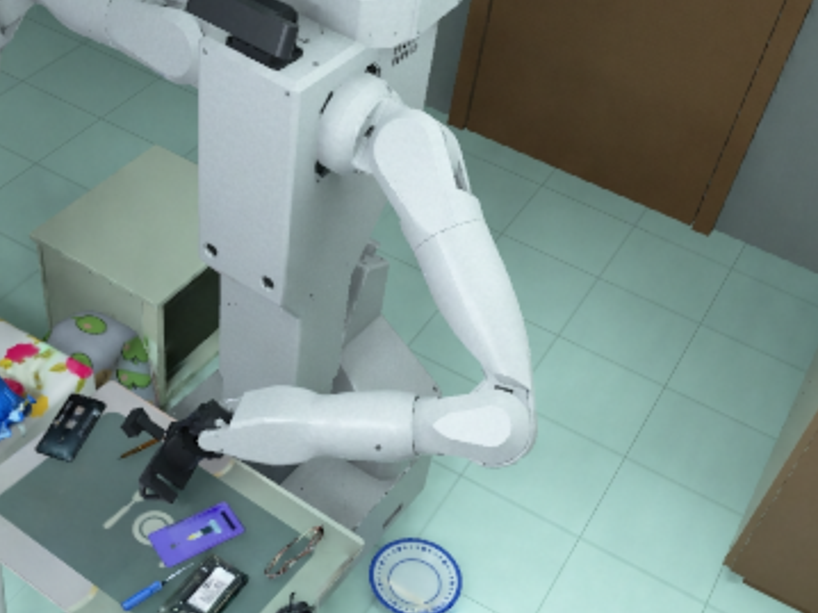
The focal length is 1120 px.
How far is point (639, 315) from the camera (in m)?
3.20
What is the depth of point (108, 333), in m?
2.51
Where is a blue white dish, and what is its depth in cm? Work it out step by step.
Position in the image: (411, 561)
Opposite edges: (369, 578), (462, 578)
Span in pixels = 462 - 369 = 93 px
True span ≈ 21.1 cm
Distance = focal length · true span / span in pixels = 1120 · 21.1 / 93 = 254.1 cm
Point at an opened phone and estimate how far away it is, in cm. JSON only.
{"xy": [183, 605], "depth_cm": 175.4}
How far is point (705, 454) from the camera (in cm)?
287.5
